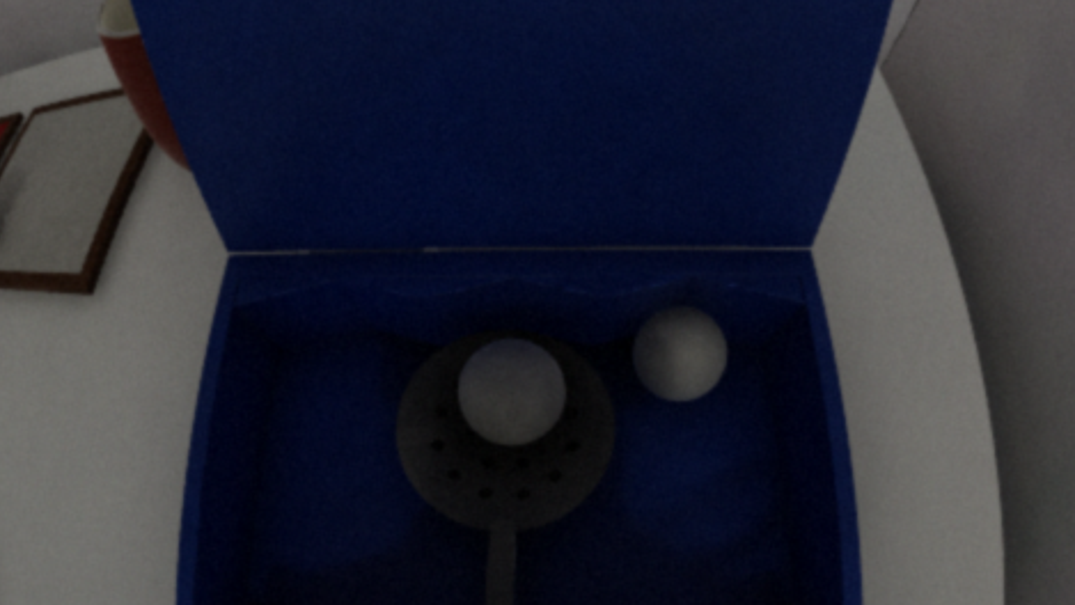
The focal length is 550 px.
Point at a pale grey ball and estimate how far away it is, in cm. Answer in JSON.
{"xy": [677, 338], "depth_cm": 14.5}
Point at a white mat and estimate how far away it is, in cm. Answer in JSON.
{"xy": [63, 170], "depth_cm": 22.3}
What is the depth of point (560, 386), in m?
0.136
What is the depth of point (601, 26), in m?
0.104
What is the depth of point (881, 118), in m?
0.233
